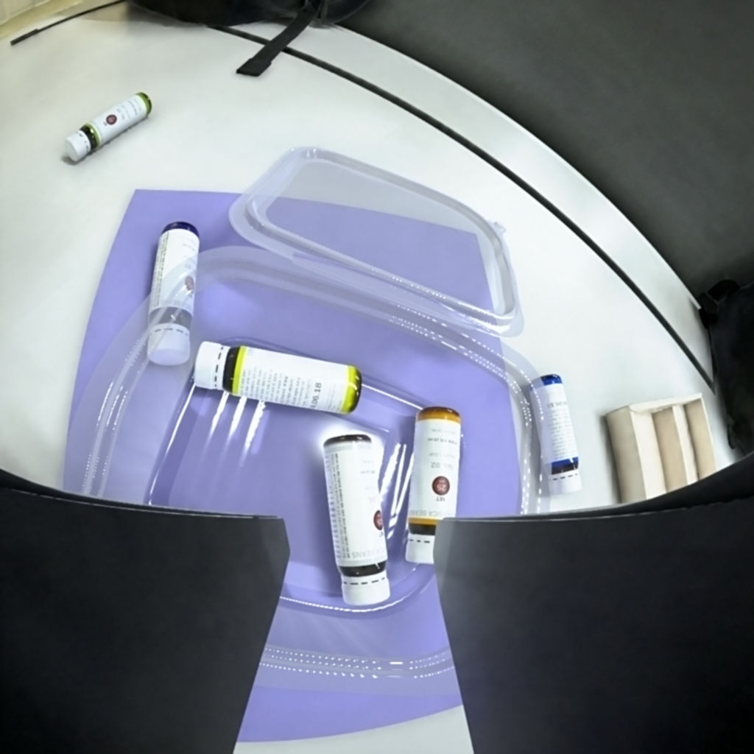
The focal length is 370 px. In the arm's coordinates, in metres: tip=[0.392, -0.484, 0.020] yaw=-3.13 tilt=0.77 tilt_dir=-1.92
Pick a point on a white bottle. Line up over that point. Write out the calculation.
White bottle: pixel (431, 500)
Where the gripper would land: (301, 519)
Error right in the image ≈ 0.057 m
Error up in the image ≈ 0.009 m
Image right, in the arm's axes = (cos(yaw), sin(yaw)) = (cos(-3.13), sin(-3.13)) = (-1.000, -0.012)
Image up, in the arm's axes = (-sin(yaw), cos(yaw)) = (0.012, -1.000)
Move = error right * image right + error up * image up = 0.057 * (-1.000, -0.012) + 0.009 * (0.012, -1.000) = (-0.057, -0.010) m
New position = tip + move = (0.392, -0.484) + (-0.057, -0.010) = (0.335, -0.494) m
Length of the move = sqrt((-0.057)^2 + (-0.010)^2) = 0.058 m
Lined up before the move (within 0.02 m)? 0.058 >= 0.02, so no
